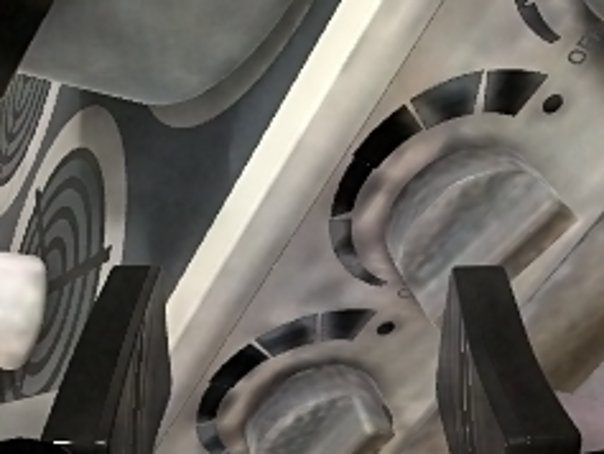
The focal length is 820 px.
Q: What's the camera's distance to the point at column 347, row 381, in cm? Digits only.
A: 21.1
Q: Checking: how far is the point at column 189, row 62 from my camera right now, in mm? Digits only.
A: 158
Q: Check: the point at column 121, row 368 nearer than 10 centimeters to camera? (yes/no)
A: yes
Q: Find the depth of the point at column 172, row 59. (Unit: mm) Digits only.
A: 156
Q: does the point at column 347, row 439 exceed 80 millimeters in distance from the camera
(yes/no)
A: yes
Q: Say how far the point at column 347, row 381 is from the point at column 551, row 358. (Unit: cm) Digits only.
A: 8.0
